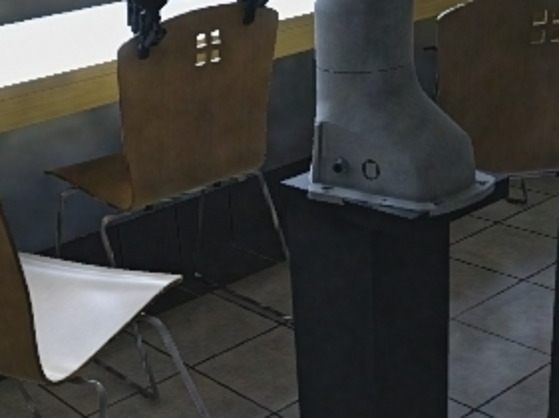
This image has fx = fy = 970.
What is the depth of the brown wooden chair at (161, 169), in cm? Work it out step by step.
Actual size ~ 51.4 cm
Endpoints: (48, 175), (262, 164)
Size in the image = sqrt((262 - 48)**2 + (175 - 164)**2) = 214 px
Distance = focal length * actual size / size in the image = 970 * 51.4 / 214 = 233.0 cm
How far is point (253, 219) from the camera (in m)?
3.061
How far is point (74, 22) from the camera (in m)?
2.633
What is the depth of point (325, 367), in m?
1.241
